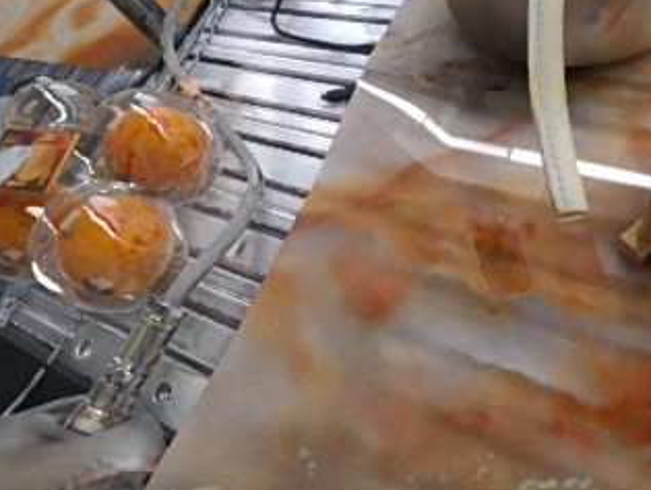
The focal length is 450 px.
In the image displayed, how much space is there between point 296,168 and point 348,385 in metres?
0.203

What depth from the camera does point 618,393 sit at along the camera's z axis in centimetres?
22.8

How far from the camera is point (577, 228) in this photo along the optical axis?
0.275 metres

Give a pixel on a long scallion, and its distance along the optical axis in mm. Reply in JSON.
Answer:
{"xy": [544, 11], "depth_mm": 209}

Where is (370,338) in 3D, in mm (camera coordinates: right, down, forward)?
(38, 65, 316)

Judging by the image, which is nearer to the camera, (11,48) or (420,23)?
(420,23)

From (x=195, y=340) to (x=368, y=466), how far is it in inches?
7.07

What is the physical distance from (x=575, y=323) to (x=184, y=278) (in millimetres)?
267

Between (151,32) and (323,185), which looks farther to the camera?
(151,32)

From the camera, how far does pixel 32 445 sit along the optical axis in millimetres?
291

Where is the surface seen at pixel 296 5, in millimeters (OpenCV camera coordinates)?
(-21, -268, 520)

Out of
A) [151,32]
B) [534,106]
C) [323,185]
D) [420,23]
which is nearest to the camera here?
[534,106]

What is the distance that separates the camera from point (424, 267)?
12.63 inches

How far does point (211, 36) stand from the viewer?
558 millimetres

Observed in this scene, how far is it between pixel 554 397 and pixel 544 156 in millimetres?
148

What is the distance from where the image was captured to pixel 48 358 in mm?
426

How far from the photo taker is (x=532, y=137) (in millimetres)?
319

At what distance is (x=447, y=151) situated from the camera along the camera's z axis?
13.80 inches
